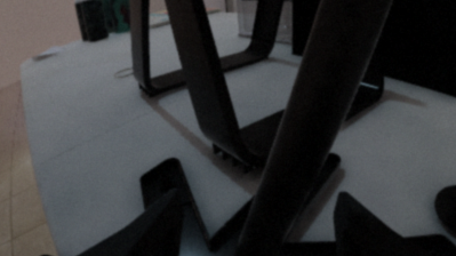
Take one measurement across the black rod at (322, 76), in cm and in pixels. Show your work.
Real size ≈ 1.5 cm
Edge pixels: (298, 68), (357, 89)
Size in the image = √((357 - 298)² + (89 - 68)²) = 63 px
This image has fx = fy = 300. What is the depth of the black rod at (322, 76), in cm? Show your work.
Distance = focal length · real size / size in the image = 300 · 1.5 / 63 = 7.1 cm
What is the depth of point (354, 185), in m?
0.205
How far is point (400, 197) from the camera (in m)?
0.189
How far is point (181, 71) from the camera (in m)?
0.426
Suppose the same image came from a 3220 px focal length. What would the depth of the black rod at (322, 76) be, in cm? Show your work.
Distance = focal length · real size / size in the image = 3220 · 1.5 / 63 = 76.7 cm
